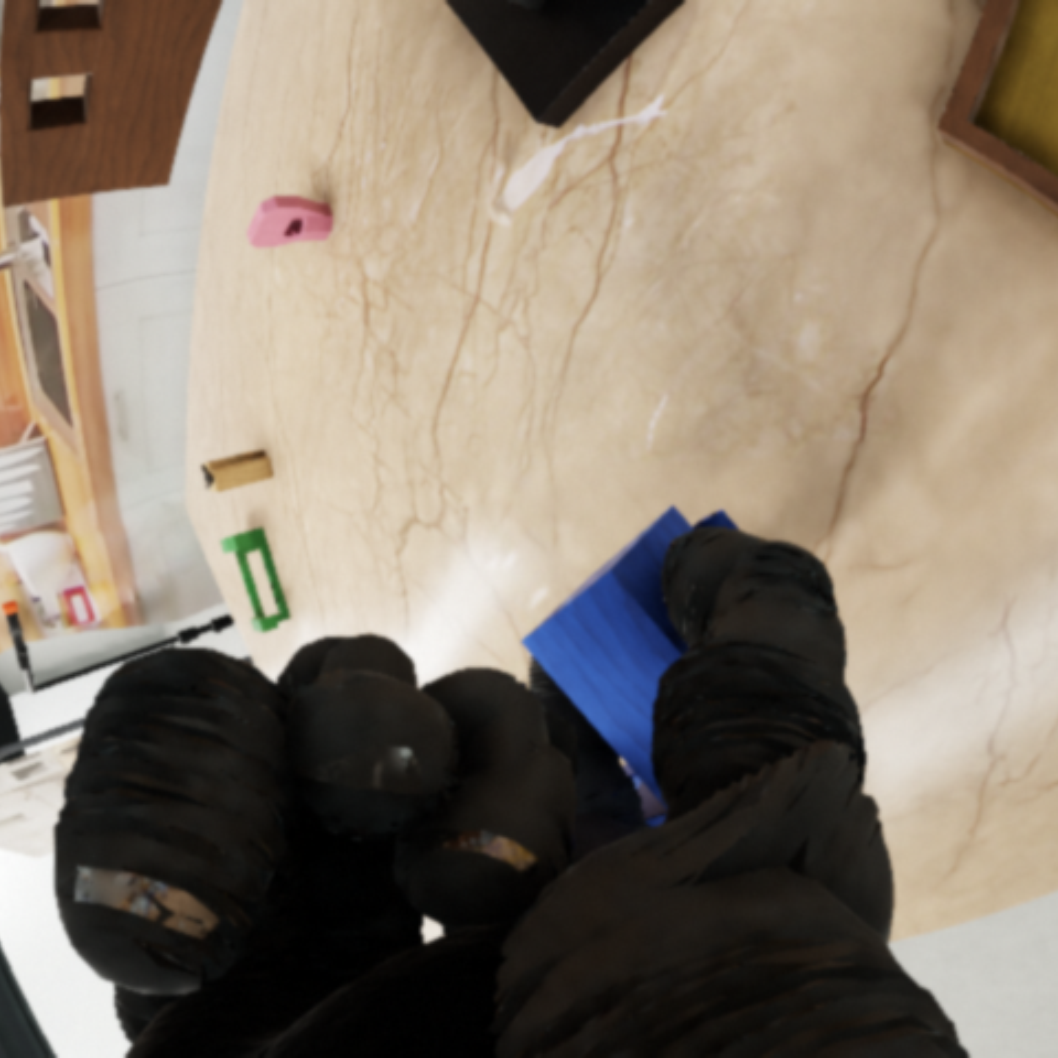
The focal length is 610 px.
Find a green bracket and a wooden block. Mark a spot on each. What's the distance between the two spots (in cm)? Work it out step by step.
Green bracket: pixel (265, 624), depth ≈ 51.2 cm
Wooden block: pixel (232, 466), depth ≈ 46.2 cm
Difference across the image ≈ 13.5 cm
Depth difference = 51.2 − 46.2 = 5.0 cm
Straight-line distance = √(difference across the image² + depth difference²) = √(13.5² + 5.0²) = 14.4 cm
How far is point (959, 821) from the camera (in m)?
0.130
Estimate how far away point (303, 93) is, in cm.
30.4
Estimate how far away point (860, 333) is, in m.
0.131
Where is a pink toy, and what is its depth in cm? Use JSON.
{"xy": [272, 223], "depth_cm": 29.7}
